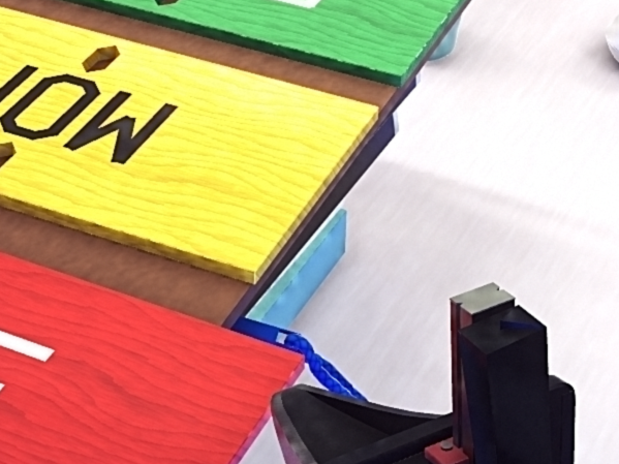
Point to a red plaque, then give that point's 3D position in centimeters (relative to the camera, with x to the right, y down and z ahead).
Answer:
(57, 432), at (-6.3, 5.0, 38.6)

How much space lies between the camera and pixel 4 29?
1.773 feet

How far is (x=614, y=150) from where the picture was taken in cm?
72.9

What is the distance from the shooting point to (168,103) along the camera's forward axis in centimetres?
50.6

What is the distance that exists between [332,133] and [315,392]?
14.5cm

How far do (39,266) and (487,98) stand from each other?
0.367 meters

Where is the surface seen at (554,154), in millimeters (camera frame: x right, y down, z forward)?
(114, -36, 722)

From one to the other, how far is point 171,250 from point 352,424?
0.112m

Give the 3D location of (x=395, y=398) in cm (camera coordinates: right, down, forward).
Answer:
(3.2, 6.2, 58.3)

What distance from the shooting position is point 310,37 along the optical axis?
543mm

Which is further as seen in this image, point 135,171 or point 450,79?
point 450,79

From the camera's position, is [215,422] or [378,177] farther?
[378,177]

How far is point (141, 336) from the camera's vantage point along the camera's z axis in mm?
416

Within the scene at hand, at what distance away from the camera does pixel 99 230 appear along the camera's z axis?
1.495 ft

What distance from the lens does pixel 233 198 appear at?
46.6 centimetres

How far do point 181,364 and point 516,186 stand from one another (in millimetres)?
323

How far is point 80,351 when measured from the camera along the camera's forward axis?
41.0cm

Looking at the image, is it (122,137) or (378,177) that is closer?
(122,137)
